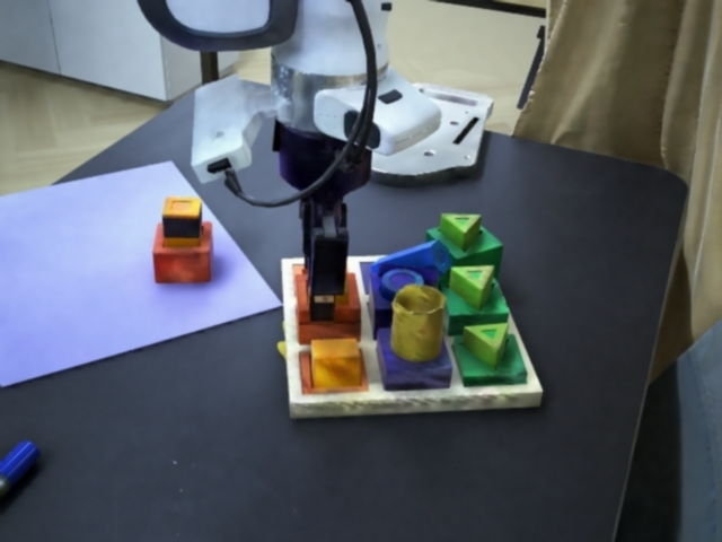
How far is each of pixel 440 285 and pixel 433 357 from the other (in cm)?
10.7

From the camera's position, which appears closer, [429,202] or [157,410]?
[157,410]

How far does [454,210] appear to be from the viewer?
98.8 centimetres

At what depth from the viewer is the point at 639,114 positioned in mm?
1103

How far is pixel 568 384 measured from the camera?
74.9cm

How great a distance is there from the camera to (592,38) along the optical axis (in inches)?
42.09

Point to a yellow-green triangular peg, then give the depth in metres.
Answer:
[469,232], 0.812 metres

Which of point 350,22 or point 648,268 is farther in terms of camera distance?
point 648,268

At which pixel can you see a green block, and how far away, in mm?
(472, 370), 720 mm

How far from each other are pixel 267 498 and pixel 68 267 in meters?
0.366

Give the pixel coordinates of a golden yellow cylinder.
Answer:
(415, 337)

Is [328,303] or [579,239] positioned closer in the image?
[328,303]

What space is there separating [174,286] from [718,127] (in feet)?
1.923

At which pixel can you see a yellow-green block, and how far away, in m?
[486, 335], 0.726 m

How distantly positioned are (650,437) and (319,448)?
35.9cm

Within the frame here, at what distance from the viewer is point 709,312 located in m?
0.883

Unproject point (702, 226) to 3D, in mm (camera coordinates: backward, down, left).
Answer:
(-923, -48, -369)

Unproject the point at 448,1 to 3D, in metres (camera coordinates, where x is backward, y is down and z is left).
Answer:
(-1.819, -0.573, -0.186)

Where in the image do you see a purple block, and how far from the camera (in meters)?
[399, 378], 0.701 meters

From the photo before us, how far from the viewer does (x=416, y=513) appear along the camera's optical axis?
62.7cm

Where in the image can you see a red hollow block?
(202, 256)

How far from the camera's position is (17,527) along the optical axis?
604 mm

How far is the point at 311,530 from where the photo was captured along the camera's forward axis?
61.2 centimetres
